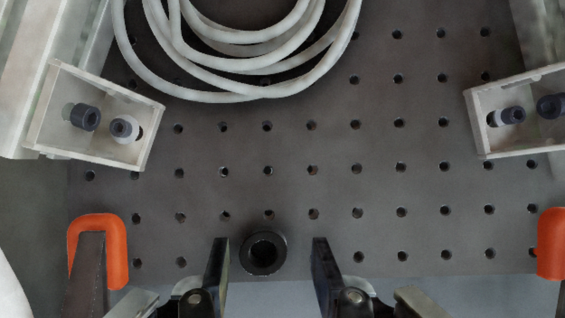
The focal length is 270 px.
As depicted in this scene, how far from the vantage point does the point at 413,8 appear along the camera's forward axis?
166 mm

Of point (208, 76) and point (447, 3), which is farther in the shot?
point (447, 3)

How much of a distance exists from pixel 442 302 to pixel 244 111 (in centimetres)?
17.1

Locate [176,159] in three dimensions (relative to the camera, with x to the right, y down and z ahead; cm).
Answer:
(-6.1, 0.0, 15.2)

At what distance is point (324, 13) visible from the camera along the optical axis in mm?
161

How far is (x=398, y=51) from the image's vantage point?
164mm

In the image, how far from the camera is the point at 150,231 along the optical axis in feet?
0.490

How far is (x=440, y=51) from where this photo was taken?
0.546ft

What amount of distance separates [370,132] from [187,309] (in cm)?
12.8

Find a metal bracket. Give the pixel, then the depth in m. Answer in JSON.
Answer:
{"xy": [111, 122], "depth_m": 0.136}

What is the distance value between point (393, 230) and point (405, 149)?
1.85 inches

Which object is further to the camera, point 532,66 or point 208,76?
point 532,66

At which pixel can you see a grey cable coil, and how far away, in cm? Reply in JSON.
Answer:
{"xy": [211, 33], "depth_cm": 13.9}

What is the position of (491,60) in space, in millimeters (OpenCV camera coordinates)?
(118, -56, 169)

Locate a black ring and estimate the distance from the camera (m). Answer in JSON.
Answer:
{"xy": [271, 236], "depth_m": 0.145}

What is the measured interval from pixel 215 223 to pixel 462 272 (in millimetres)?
144

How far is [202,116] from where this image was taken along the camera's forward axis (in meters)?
0.154

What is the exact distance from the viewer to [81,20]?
0.398 feet

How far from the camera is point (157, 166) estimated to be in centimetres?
15.1

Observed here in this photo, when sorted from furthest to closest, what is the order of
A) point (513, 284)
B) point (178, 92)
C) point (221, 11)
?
point (513, 284)
point (221, 11)
point (178, 92)
